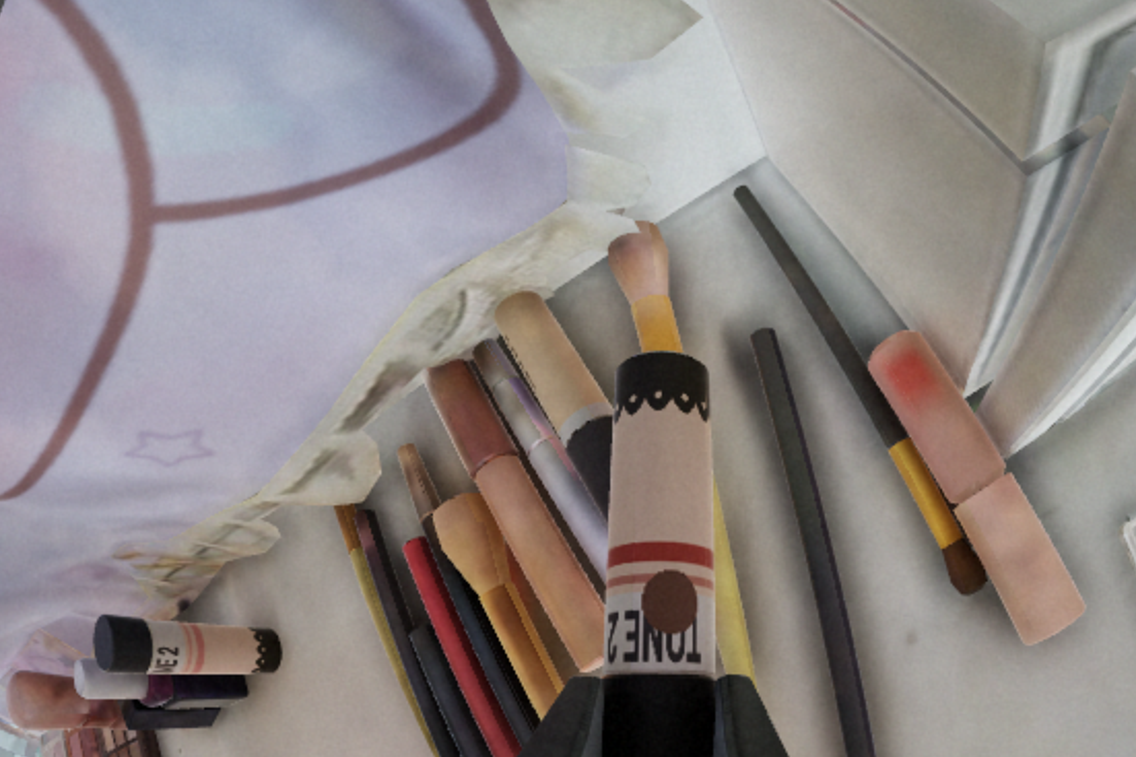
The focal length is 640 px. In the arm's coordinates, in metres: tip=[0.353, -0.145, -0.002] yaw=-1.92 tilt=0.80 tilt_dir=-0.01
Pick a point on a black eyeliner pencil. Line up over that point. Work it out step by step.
Black eyeliner pencil: pixel (817, 564)
Spot straight below the gripper: (678, 689)
Offset right in the image ≈ 0.020 m
Offset up in the image ≈ 0.024 m
Image right, in the arm's axes = (cos(yaw), sin(yaw)) = (cos(-1.92), sin(-1.92)) = (-0.342, -0.940)
Image up, in the arm's axes = (-sin(yaw), cos(yaw)) = (0.940, -0.342)
Move = offset right * image right + offset up * image up = 0.020 * (-0.342, -0.940) + 0.024 * (0.940, -0.342) = (0.016, -0.027) m
New position = tip + move = (0.353, -0.145) + (0.016, -0.027) = (0.369, -0.172) m
Distance to move = sqrt(0.016^2 + (-0.027)^2) = 0.031 m
Lined up before the move (within 0.02 m)? 0.031 >= 0.02, so no
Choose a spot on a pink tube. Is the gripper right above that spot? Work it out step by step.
Pink tube: pixel (961, 473)
Spot straight below the gripper: (678, 689)
Offset right in the image ≈ 0.055 m
Offset up in the image ≈ 0.042 m
Image right, in the arm's axes = (cos(yaw), sin(yaw)) = (cos(-1.92), sin(-1.92)) = (-0.342, -0.940)
Image up, in the arm's axes = (-sin(yaw), cos(yaw)) = (0.940, -0.342)
Move = offset right * image right + offset up * image up = 0.055 * (-0.342, -0.940) + 0.042 * (0.940, -0.342) = (0.021, -0.066) m
New position = tip + move = (0.353, -0.145) + (0.021, -0.066) = (0.374, -0.211) m
Distance to move = sqrt(0.021^2 + (-0.066)^2) = 0.069 m
Lined up (within 0.02 m)? 0.069 >= 0.02, so no
